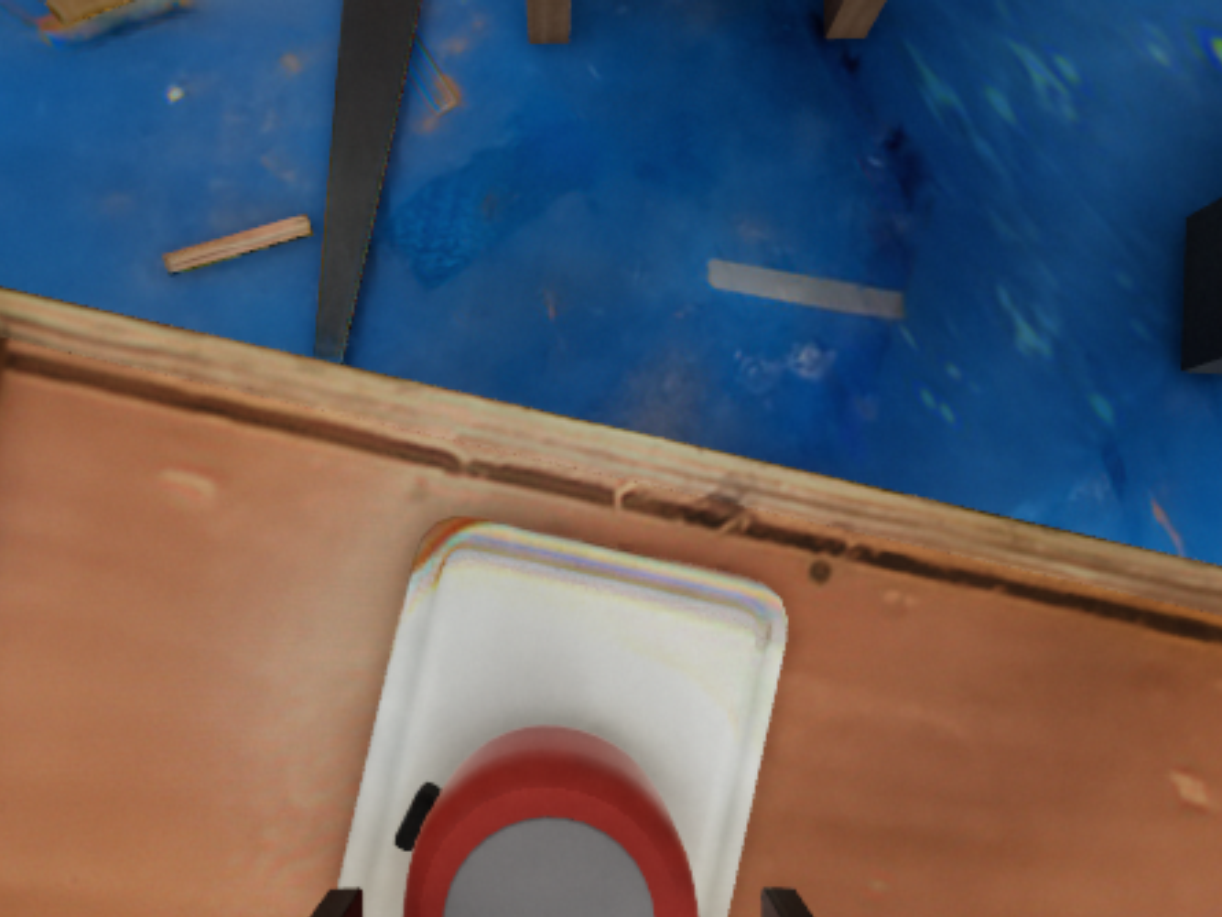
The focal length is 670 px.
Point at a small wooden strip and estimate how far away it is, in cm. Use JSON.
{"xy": [251, 237], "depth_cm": 54.6}
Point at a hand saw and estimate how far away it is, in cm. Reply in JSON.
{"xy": [391, 37], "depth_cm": 54.7}
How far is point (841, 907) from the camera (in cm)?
21.2
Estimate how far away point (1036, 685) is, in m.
0.215
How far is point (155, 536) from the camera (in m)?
0.212
